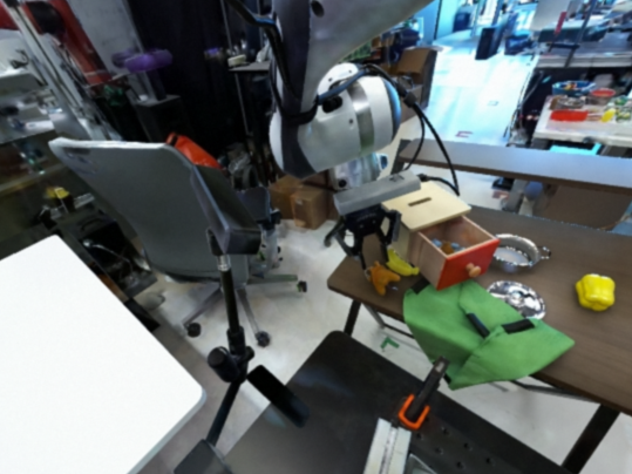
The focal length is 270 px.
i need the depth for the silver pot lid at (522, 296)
53.2 centimeters.
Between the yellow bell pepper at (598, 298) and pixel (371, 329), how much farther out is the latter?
78.8 centimeters.
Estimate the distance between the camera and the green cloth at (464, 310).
50.9 centimeters.
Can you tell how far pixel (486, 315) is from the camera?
50.1 centimeters.
